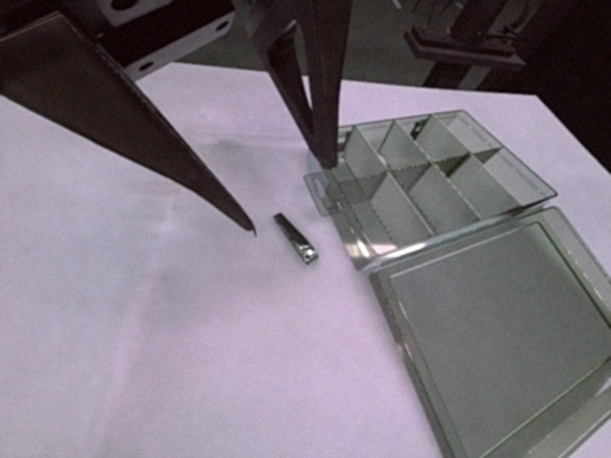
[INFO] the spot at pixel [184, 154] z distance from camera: 6.1 cm.
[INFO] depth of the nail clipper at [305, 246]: 15.9 cm.
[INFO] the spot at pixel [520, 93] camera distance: 102.2 cm.
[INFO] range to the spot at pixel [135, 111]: 5.0 cm.
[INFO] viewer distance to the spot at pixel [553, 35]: 91.3 cm.
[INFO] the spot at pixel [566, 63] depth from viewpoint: 87.0 cm.
